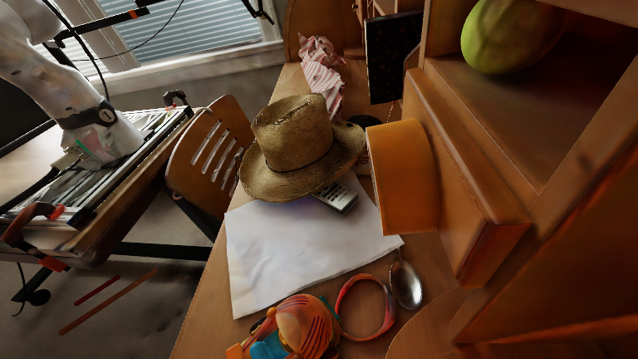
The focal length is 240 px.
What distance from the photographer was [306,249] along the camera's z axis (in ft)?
1.272

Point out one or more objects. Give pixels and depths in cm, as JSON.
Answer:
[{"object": "tape roll", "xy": [395, 182], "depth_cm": 19.8}, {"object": "wooden chair", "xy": [178, 181], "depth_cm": 59.2}, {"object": "towel", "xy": [327, 84], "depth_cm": 65.0}, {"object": "straw hat", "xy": [274, 158], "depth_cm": 48.4}]

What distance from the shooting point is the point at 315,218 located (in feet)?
1.425

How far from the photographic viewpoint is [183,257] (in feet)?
3.876

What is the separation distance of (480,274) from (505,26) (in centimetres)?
17.1

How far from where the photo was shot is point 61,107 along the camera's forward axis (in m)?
0.558

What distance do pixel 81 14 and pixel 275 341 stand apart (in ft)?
5.139

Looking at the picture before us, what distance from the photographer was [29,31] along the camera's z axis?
493 millimetres

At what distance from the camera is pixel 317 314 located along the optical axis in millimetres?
275

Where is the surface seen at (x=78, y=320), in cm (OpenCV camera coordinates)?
(-76.2, 44.6, 75.0)

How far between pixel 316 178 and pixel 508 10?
1.165 ft

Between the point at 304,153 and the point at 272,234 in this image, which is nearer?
the point at 272,234

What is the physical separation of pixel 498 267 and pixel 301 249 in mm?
284

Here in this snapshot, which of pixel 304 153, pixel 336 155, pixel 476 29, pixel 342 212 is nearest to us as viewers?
pixel 476 29

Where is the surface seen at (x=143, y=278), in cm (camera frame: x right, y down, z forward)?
(-61.0, 34.5, 82.3)

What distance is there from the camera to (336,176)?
442mm

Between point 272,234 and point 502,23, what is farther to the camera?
point 272,234

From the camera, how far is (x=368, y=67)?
0.359m
